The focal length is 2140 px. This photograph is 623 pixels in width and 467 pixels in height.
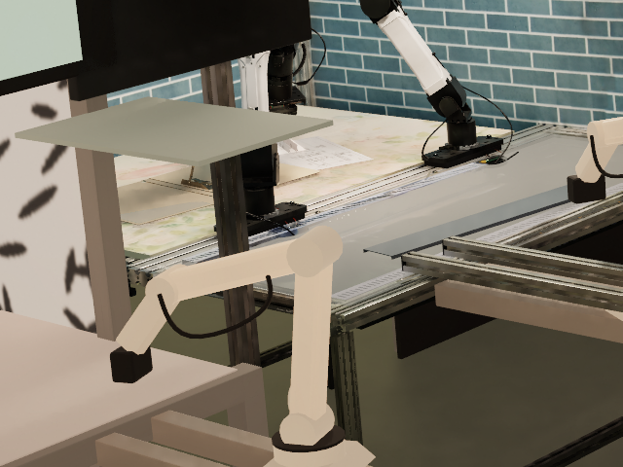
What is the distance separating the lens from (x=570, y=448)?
4570mm

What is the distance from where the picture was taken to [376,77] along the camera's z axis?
516.8cm

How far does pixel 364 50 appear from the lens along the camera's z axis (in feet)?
16.967

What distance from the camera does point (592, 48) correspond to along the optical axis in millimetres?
4685

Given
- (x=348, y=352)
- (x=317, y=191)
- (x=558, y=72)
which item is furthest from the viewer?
(x=558, y=72)

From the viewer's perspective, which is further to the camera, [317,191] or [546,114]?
[546,114]

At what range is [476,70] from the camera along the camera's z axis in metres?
4.933

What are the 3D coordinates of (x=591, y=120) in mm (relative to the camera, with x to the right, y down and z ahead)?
(620, -251, 4743)

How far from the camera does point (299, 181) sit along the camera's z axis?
14.863 feet

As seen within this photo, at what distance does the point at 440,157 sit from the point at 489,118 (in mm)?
449

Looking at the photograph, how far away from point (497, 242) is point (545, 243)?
0.108 m

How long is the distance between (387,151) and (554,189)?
1.875 ft

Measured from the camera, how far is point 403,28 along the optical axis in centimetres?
453.2

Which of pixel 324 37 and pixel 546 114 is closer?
pixel 546 114

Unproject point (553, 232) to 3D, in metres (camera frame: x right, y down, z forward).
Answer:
(0.452, -0.003, 4.002)

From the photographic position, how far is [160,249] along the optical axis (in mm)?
4107

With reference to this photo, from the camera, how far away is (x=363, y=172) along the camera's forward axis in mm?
4556

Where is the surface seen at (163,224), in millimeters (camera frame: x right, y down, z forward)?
(-297, -19, 4287)

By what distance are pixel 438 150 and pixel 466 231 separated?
0.602 m

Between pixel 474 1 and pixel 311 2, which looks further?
pixel 311 2

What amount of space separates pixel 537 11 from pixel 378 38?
0.504 m

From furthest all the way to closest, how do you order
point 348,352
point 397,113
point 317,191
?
point 397,113, point 317,191, point 348,352

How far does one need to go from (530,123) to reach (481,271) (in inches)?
48.76
